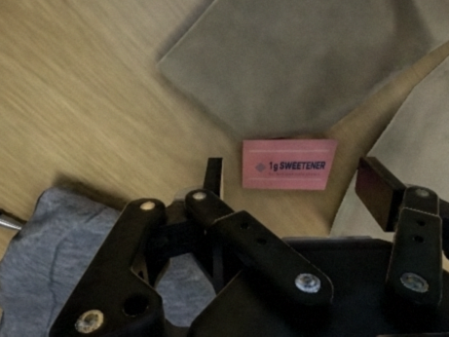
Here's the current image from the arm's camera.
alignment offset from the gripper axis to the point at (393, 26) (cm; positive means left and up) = -5.8, 7.1
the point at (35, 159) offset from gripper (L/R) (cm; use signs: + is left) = 15.4
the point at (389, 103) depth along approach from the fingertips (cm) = 2.8
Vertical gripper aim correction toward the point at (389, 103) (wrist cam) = up
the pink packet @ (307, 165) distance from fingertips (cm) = 2.8
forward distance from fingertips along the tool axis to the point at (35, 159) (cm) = 2.9
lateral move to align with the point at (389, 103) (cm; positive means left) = -6.4
